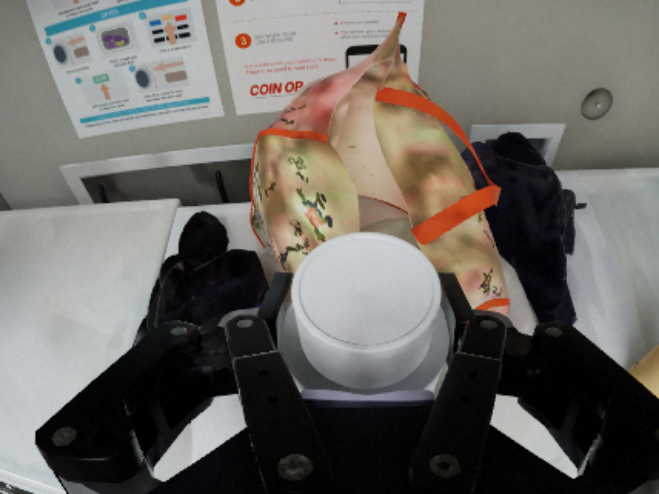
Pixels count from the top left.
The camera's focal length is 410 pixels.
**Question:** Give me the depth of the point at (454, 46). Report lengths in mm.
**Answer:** 778 mm or so.

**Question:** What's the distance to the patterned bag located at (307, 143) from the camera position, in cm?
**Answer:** It's roughly 50.9 cm from the lens.

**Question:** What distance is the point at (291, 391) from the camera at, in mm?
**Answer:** The point at (291, 391) sits about 82 mm away.

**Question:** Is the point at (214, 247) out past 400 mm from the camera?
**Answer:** Yep

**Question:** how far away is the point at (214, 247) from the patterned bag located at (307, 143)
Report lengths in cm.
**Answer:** Around 33.6 cm, point to point.

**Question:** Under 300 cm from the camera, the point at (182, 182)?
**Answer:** Yep

